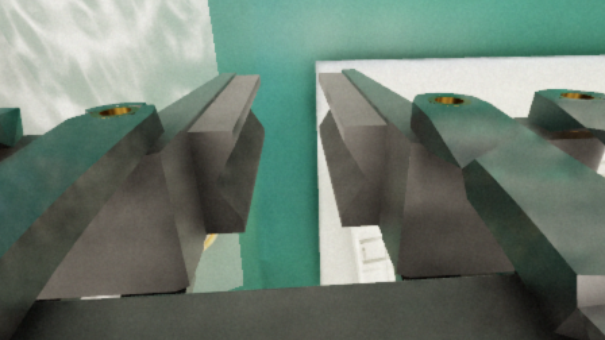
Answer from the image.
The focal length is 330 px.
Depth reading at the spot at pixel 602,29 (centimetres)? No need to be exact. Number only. 17
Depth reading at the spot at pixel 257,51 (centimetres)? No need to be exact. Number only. 17
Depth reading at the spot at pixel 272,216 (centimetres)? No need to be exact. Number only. 22
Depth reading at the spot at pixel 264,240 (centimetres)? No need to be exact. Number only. 23
